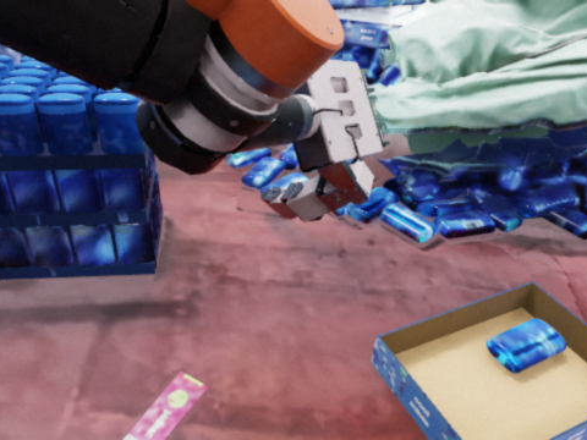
The Euclidean distance from the pink paper slip seen at 171,400 to the loose blue pack seen at 521,345 measures 29.6 centimeters.
Point 491,110 has a depth from the camera of 54.5 centimeters.
The camera is separated from the pink paper slip seen at 171,400 by 39.4 centimeters.
The distance between the lens and the loose blue pack seen at 521,345 is 44.3 centimeters.
